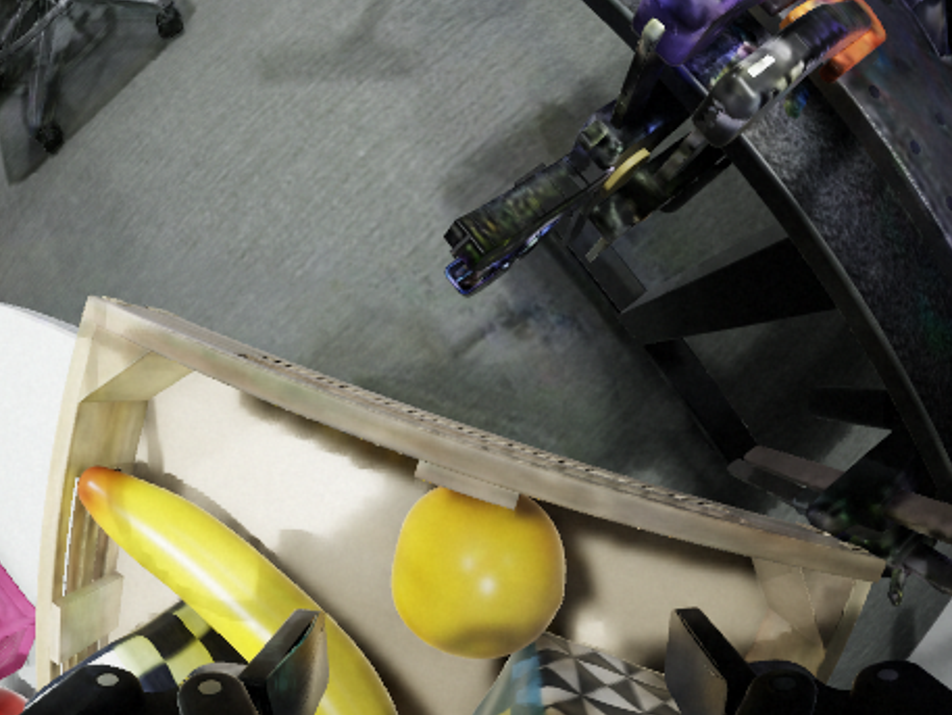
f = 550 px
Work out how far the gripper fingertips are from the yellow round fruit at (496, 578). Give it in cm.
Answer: ~2.5 centimeters.
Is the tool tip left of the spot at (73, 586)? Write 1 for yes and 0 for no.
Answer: 0
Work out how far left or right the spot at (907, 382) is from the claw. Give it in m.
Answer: Right 0.150 meters.
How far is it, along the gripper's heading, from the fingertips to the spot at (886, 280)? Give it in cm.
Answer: ~3.4 centimeters.
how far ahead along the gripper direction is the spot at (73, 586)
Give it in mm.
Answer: ~47 millimeters.
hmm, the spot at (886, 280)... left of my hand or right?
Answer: Right.
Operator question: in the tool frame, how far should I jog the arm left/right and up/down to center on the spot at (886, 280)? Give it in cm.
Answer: Right 14.1 centimeters; up 9.6 centimeters.
